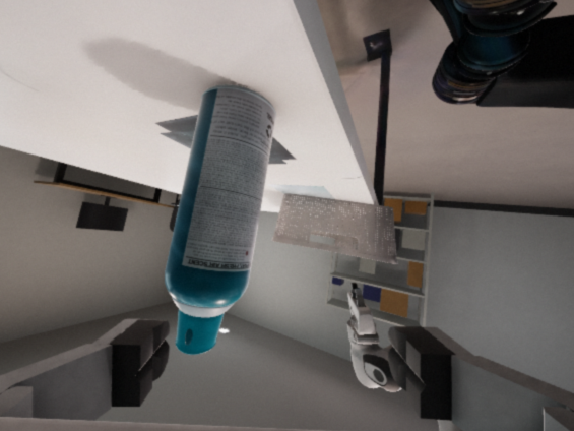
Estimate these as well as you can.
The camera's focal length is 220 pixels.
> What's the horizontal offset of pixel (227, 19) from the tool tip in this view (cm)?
Left by 2.5 centimeters.
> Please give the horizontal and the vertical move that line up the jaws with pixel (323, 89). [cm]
Right by 3.3 centimeters / up by 12.9 centimeters.
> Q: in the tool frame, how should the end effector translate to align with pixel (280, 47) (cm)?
Right by 0.3 centimeters / up by 13.8 centimeters.
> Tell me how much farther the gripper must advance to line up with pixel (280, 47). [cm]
4.3 centimeters.
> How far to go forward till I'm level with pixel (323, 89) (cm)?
7.4 centimeters.
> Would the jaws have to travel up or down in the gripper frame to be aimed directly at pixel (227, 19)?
Up.
